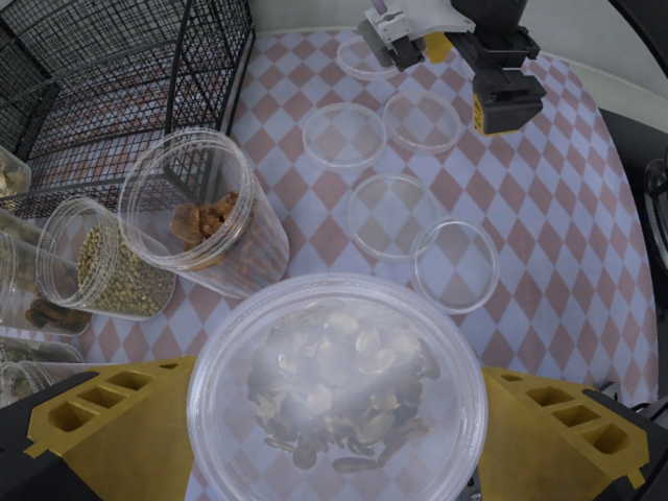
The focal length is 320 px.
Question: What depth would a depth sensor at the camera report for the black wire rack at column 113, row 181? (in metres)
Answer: 0.210 m.

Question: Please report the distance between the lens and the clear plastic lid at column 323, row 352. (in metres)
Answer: 0.079 m.

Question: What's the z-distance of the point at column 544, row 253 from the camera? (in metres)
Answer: 0.270 m.

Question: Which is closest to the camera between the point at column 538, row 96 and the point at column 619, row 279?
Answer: The point at column 538, row 96.

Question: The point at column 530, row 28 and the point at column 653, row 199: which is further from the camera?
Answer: The point at column 530, row 28.

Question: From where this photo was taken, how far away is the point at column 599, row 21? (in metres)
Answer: 0.263 m.

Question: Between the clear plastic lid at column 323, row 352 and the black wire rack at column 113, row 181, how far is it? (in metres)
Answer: 0.235 m.

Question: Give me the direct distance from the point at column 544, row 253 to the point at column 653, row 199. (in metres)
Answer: 0.232 m.

